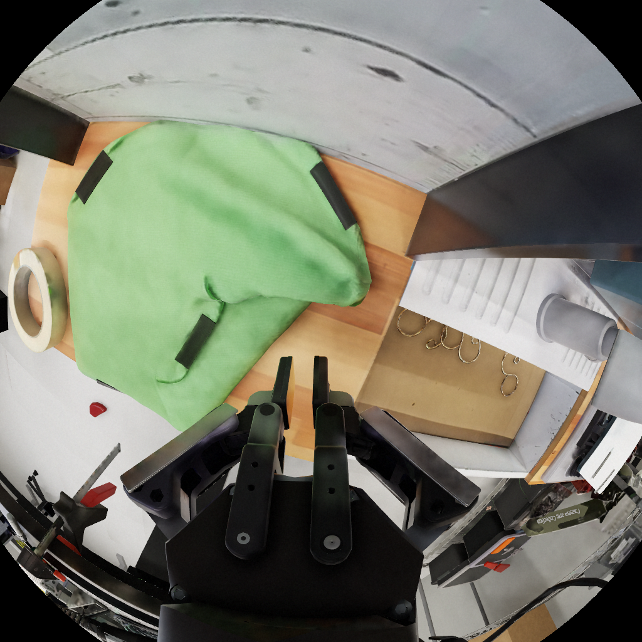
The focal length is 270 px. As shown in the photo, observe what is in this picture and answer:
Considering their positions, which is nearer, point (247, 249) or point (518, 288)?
point (247, 249)

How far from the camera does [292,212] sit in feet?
0.526

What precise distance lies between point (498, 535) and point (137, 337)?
1458 millimetres

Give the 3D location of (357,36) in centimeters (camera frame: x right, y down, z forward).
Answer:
(1.1, -8.9, 4.9)

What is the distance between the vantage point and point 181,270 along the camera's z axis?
0.160 metres

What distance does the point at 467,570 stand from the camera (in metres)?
0.780

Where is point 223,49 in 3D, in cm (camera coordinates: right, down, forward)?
(-4.1, -11.3, 6.5)

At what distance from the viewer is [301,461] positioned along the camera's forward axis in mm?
923

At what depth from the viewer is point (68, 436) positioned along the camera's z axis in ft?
3.063

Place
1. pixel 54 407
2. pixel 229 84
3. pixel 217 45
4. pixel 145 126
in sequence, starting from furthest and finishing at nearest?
pixel 54 407 > pixel 145 126 > pixel 229 84 > pixel 217 45

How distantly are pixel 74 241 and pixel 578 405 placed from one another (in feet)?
2.037

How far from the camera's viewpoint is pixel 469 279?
188 millimetres

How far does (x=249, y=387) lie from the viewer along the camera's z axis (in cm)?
20.8

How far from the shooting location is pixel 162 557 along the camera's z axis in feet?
0.751

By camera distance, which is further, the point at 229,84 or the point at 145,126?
the point at 145,126

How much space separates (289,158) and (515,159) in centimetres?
13.7

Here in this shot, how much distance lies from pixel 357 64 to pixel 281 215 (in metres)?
0.105
